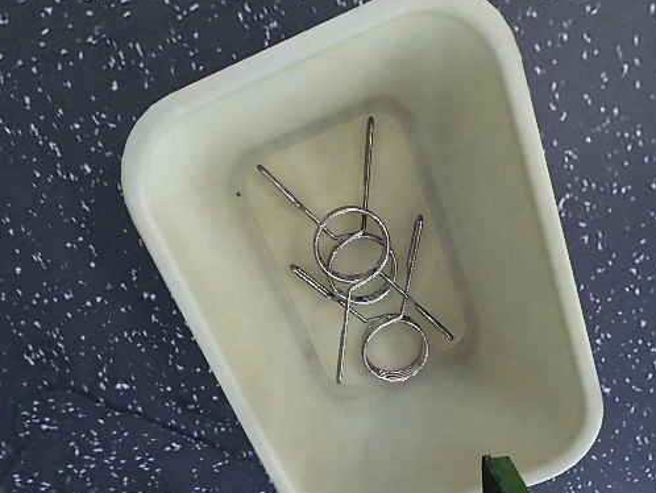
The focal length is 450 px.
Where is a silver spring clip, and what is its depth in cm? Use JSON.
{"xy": [395, 376], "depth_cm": 39.7}
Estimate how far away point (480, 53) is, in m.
0.21
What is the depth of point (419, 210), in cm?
36.8
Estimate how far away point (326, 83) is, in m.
0.26
